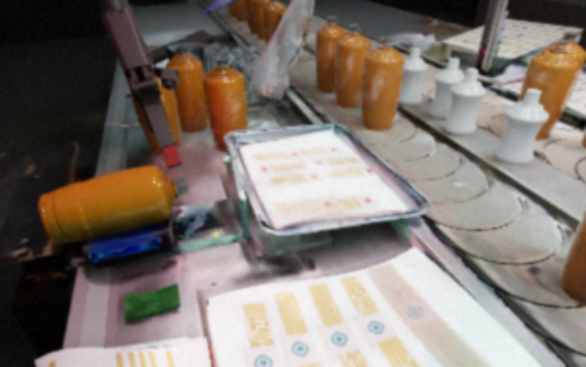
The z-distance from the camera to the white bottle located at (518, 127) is 27.6 in.
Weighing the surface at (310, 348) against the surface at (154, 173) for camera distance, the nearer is the surface at (310, 348).
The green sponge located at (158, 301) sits 19.3 in from the camera.
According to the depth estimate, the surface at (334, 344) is 16.8 in from the camera.
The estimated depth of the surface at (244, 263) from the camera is 21.9 in.
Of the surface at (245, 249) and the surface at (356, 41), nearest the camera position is the surface at (245, 249).
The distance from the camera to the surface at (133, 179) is 21.0 in.
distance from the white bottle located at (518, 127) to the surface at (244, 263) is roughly 21.4 in
